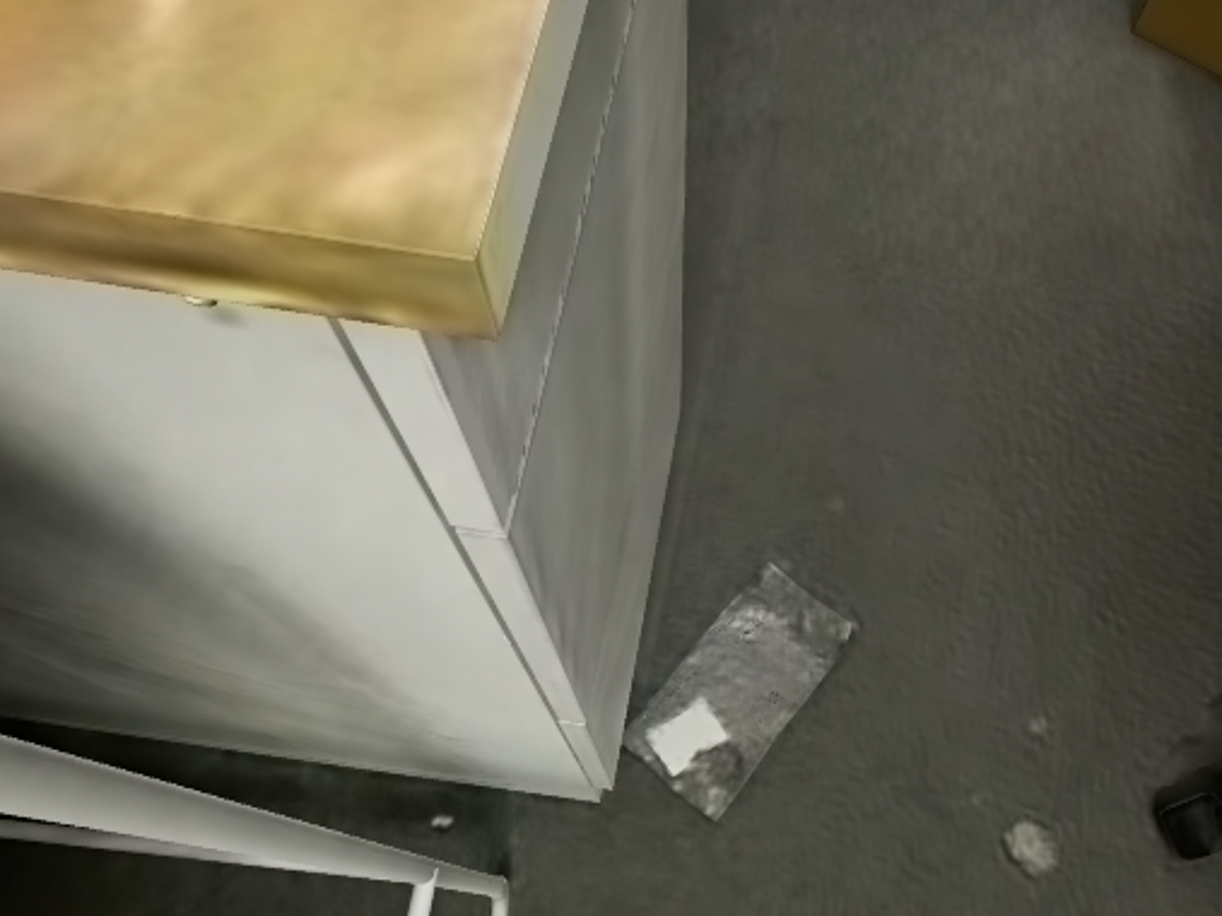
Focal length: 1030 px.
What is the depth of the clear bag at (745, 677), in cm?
104.7
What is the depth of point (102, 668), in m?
0.65
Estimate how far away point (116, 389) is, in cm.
25.1
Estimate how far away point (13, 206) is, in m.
0.17
